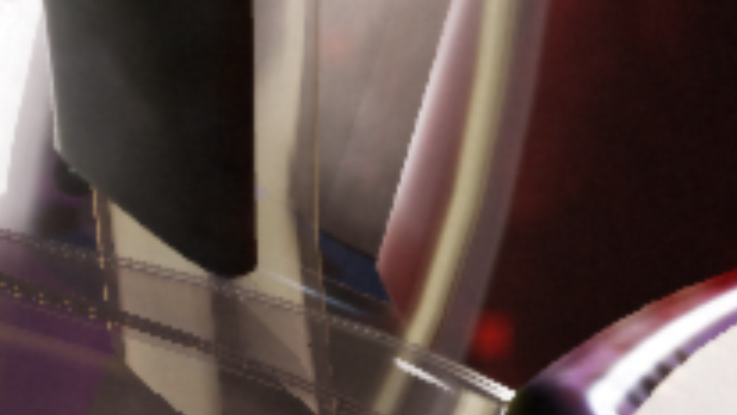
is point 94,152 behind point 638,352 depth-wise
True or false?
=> true
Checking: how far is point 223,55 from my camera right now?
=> about 760 mm
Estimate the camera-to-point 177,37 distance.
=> about 761 mm
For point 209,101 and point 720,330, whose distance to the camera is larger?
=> point 209,101
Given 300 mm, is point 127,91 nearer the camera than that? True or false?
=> false
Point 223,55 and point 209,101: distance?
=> about 7 mm
